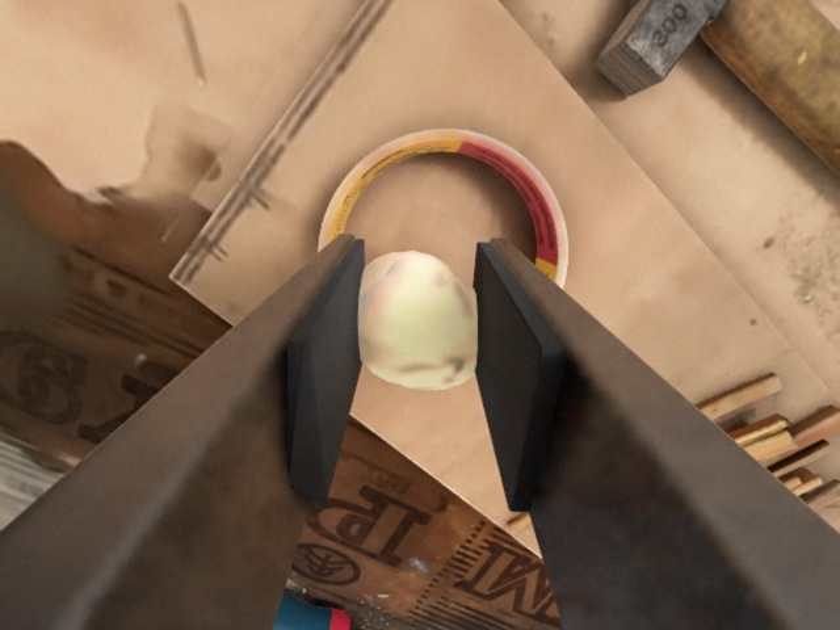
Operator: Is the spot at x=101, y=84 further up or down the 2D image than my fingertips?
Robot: The spot at x=101, y=84 is further up in the 2D image.
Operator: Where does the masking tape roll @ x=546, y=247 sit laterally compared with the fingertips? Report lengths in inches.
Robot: Should be 1.8 inches to the right.
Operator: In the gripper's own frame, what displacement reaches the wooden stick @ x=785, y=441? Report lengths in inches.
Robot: It's 6.2 inches to the right, 3.2 inches down and 1.2 inches forward.
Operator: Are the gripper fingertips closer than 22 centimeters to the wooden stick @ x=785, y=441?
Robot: Yes.
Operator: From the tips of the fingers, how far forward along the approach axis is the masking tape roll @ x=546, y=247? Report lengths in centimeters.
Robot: Looks like 4.5 centimeters.
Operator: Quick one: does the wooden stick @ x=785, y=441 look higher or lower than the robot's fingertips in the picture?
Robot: In the picture, the wooden stick @ x=785, y=441 appears lower than the robot's fingertips.
